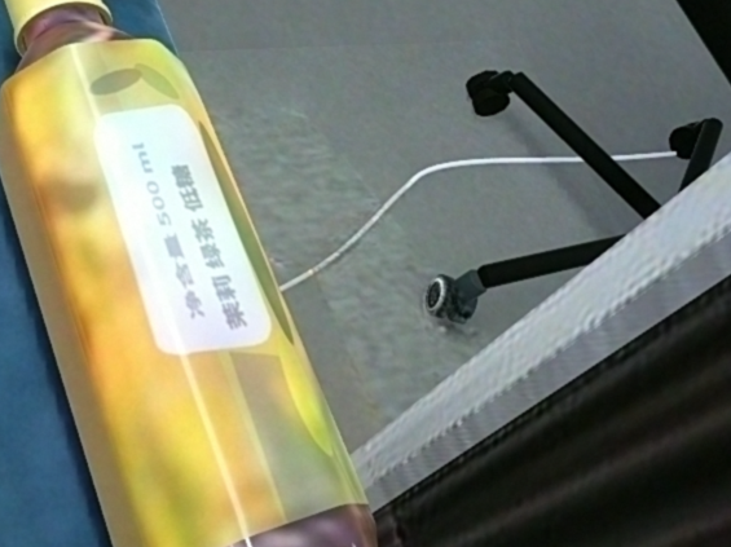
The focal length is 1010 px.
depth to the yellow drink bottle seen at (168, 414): 24.2 cm
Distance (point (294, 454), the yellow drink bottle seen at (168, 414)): 3.2 cm
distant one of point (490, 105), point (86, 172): point (490, 105)
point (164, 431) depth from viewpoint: 24.2 cm
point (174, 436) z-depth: 24.1 cm
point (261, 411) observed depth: 24.8 cm
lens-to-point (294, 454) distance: 24.7 cm
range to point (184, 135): 27.8 cm
